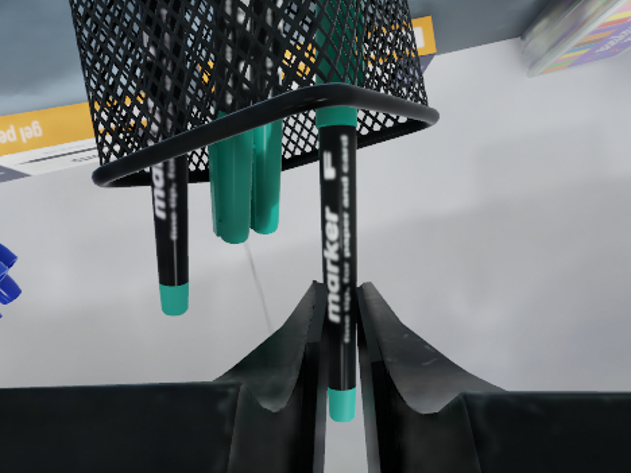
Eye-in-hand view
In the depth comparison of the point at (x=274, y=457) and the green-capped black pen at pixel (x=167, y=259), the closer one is the point at (x=274, y=457).
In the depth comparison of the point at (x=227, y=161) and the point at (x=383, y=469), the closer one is the point at (x=383, y=469).
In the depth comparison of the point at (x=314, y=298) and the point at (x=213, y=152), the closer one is the point at (x=314, y=298).
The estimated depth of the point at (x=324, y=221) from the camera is 146 mm.
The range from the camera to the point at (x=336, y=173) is 143 mm.
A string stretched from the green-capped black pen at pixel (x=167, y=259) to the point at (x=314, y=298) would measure 49 mm.
